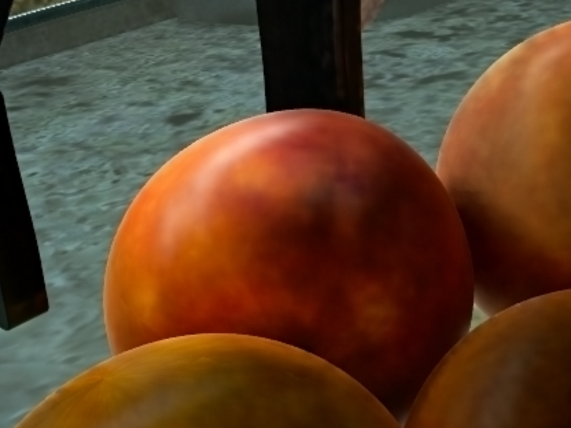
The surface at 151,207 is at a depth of 15 cm.
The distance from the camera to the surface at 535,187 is 16 cm.
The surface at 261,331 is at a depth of 14 cm.
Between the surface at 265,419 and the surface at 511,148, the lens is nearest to the surface at 265,419.
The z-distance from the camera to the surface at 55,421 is 11 cm.
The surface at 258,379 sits 11 cm from the camera.
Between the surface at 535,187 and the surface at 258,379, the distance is 7 cm.
